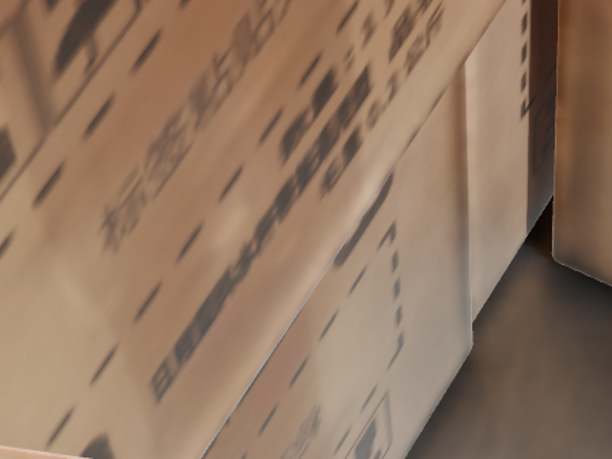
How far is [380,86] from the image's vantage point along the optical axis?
298 mm

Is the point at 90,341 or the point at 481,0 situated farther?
the point at 481,0

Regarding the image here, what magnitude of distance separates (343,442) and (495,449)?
4.7 cm

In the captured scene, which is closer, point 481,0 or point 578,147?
point 481,0

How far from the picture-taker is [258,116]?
267 mm

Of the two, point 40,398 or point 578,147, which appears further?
point 578,147

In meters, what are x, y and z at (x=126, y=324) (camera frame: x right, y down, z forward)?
(-0.018, 0.010, 0.259)

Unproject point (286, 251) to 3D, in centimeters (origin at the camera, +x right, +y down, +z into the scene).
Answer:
(-0.2, 0.3, 29.3)

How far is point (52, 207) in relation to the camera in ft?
0.76

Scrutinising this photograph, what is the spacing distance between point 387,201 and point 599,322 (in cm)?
9.2

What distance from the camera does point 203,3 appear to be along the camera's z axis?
0.24 metres

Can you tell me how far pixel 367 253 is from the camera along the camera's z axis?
36.0cm

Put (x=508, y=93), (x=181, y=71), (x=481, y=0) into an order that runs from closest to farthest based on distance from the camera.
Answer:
(x=181, y=71) → (x=481, y=0) → (x=508, y=93)

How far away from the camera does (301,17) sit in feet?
0.87

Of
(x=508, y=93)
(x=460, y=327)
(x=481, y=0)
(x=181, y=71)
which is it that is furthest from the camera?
(x=460, y=327)

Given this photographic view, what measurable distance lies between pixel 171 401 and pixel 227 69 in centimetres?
4.4

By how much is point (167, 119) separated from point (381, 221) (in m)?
0.12

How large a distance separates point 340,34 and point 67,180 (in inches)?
2.20

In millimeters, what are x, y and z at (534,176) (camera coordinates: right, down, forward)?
(38, -9, 432)

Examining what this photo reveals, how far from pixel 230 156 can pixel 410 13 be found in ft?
0.13

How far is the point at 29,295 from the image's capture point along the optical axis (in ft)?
0.77

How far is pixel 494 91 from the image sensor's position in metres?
0.39

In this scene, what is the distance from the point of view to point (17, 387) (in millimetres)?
242
